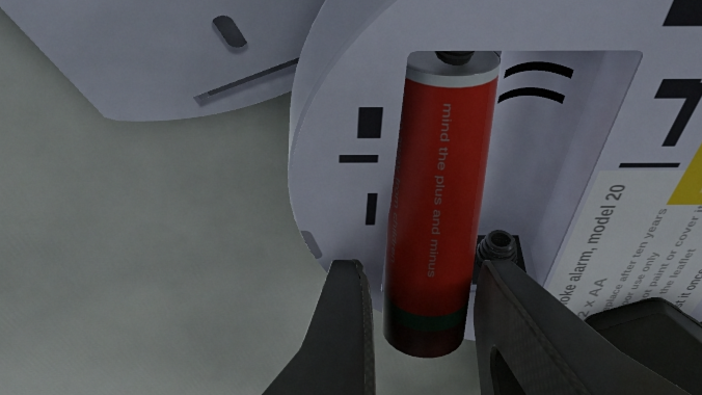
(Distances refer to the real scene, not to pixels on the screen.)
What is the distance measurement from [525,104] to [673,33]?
0.099 feet

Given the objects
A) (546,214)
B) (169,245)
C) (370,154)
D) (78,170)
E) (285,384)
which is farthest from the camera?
(169,245)

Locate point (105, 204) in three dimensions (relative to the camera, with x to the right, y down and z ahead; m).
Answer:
(-0.056, 0.002, 0.163)

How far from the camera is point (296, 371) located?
8.2cm

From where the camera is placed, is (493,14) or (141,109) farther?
(141,109)

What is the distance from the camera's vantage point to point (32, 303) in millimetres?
192

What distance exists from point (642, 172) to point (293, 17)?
6.0 centimetres

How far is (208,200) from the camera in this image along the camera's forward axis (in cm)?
16.5

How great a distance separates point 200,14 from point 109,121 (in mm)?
36

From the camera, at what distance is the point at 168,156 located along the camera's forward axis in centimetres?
15.3

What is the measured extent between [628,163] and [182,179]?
94 millimetres

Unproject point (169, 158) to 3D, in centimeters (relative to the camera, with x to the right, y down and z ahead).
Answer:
(-3.9, -0.8, 15.4)

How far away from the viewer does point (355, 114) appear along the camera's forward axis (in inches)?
3.74

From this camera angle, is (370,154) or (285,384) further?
(370,154)

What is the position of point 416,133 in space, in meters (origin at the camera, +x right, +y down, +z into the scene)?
(0.009, -0.009, 0.099)

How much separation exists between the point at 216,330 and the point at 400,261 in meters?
0.115

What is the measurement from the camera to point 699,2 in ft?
0.274

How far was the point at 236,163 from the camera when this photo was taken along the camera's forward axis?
157 mm

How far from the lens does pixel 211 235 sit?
6.93 inches

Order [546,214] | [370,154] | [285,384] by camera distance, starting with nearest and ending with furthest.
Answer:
[285,384] < [370,154] < [546,214]

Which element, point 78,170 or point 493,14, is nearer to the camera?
point 493,14

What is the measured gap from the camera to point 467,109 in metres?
0.096

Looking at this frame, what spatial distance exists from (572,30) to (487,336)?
0.168ft
